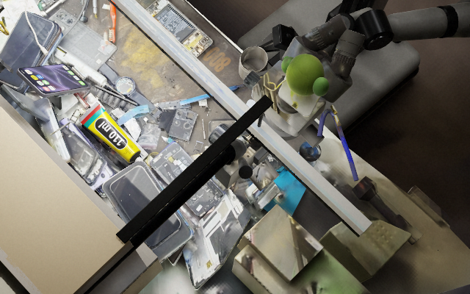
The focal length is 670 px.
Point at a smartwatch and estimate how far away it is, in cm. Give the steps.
Position in the image: (125, 82)
Opposite edges: (103, 64), (158, 118)
Apparent size = √((158 − 103)² + (118 − 64)²) = 77 px
Actual size ≈ 17.0 cm
Depth = focal length × actual size ÷ apparent size = 670 × 17.0 ÷ 77 = 147.9 cm
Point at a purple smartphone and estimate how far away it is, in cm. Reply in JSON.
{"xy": [54, 79], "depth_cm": 129.8}
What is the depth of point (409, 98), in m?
2.439
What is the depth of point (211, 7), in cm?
252.2
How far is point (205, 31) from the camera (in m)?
1.459
